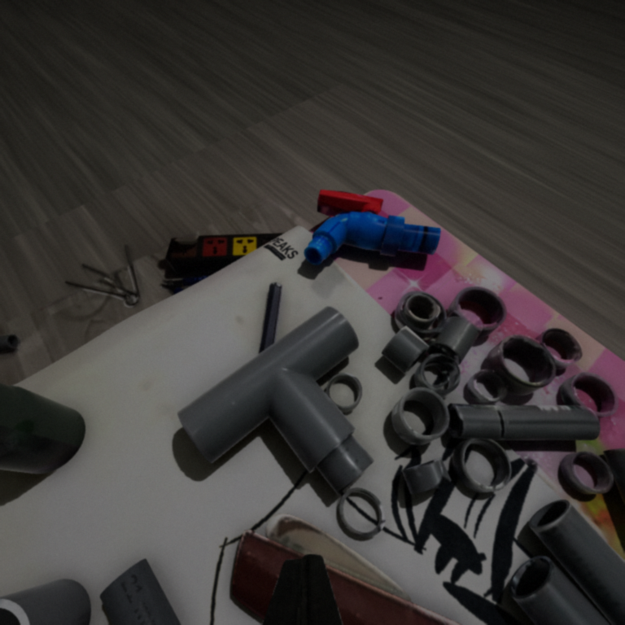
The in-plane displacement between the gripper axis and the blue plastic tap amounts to 46mm to the right and 83mm up.
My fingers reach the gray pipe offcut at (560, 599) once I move 112mm to the right, 75mm down and 44mm forward.
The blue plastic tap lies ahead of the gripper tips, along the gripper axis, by 200mm.
